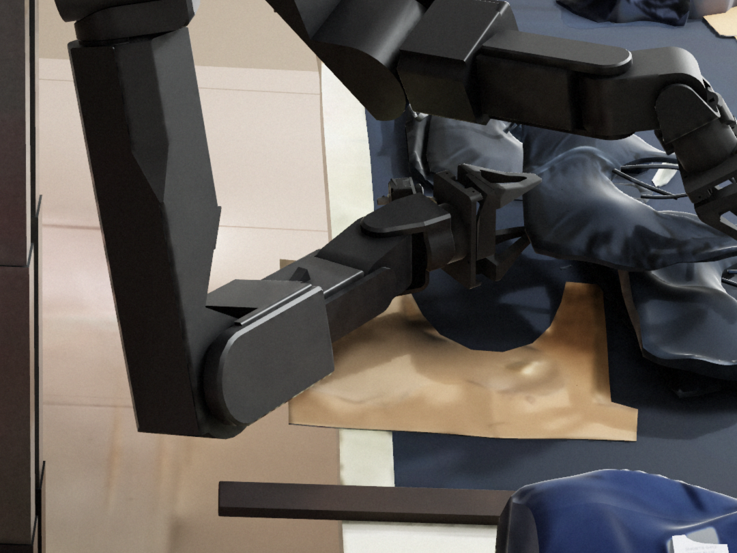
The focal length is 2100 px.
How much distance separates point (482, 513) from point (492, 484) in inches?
2.35

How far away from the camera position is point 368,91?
6.849ft

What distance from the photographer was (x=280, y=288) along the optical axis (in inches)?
70.68

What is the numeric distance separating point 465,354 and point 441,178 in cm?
17.1

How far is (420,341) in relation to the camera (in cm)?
203.2

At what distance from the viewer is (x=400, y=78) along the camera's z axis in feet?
6.727

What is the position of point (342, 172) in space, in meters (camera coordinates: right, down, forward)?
(-0.029, -0.115, 2.321)

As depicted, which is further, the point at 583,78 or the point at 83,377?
the point at 83,377

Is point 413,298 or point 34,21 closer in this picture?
point 34,21

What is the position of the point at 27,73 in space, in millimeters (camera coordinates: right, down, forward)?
(-304, -181, 1868)

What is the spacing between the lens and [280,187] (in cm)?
401.2

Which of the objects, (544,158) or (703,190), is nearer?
(703,190)

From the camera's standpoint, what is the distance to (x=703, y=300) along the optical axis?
2.010m

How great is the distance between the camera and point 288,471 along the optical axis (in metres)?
3.238

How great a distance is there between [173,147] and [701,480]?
0.579m

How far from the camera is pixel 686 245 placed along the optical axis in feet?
6.700

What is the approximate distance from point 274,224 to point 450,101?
73.85 inches
